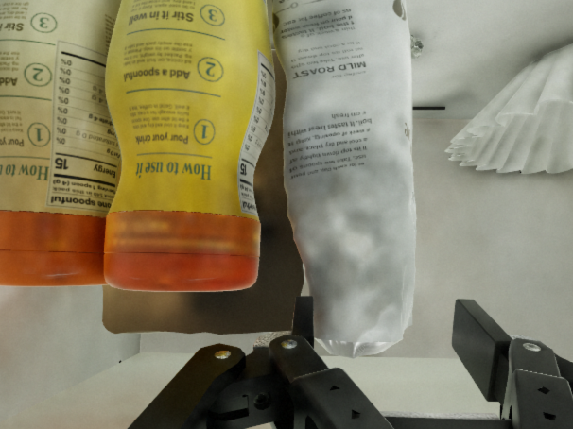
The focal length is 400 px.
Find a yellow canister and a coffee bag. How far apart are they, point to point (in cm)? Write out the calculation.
Yellow canister: pixel (179, 116), depth ≈ 17.3 cm
Coffee bag: pixel (331, 153), depth ≈ 19.1 cm
Gap in the image plane ≈ 6.8 cm
Depth gap = 19.1 - 17.3 = 1.8 cm
Straight-line distance = sqrt(gap in the image plane^2 + depth gap^2) = sqrt(6.8^2 + 1.8^2) = 7.0 cm
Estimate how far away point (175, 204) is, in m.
0.170
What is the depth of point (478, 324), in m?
0.138
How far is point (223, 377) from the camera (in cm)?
10.2
